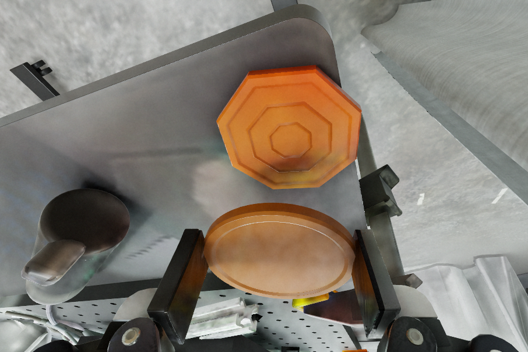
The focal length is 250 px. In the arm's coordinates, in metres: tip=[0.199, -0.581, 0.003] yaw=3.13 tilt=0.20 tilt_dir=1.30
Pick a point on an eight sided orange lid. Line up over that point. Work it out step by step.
Eight sided orange lid: pixel (317, 138)
Spot straight below the gripper: (284, 186)
Gap right in the picture: about 0.016 m
Gap up in the picture: about 0.031 m
Picture right, in the arm's axes = (cos(yaw), sin(yaw)) = (cos(3.13), sin(3.13)) = (-1.000, 0.012)
Picture up, in the arm's axes = (-sin(yaw), cos(yaw)) = (-0.012, -1.000)
Move = gap right * picture right + gap up * picture up = 0.016 * (-1.000, 0.012) + 0.031 * (-0.012, -1.000) = (-0.016, -0.031) m
Target = tip + move = (0.199, -0.581) + (-0.016, -0.031) = (0.183, -0.612) m
Length of the move = sqrt((-0.016)^2 + (-0.031)^2) = 0.035 m
Lined up to begin with (within 0.02 m)? 0.035 >= 0.02, so no
